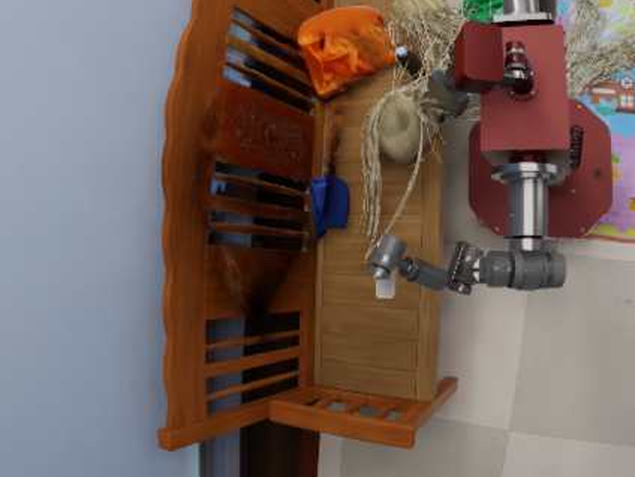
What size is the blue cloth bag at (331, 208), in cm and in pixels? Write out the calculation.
Physical size ~ 20.0 cm
Edges: (327, 175), (334, 227)
Size in the image = sqrt((334 - 327)**2 + (227 - 175)**2) = 52 px
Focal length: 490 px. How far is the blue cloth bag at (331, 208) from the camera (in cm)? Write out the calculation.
Distance from the camera = focal length * physical size / size in the image = 490 * 20.0 / 52 = 188.5 cm
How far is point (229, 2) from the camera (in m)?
1.40
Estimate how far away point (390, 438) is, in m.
1.43
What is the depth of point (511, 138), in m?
0.90
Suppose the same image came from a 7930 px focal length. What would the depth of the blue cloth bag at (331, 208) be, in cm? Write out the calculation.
Distance from the camera = focal length * physical size / size in the image = 7930 * 20.0 / 52 = 3050.0 cm
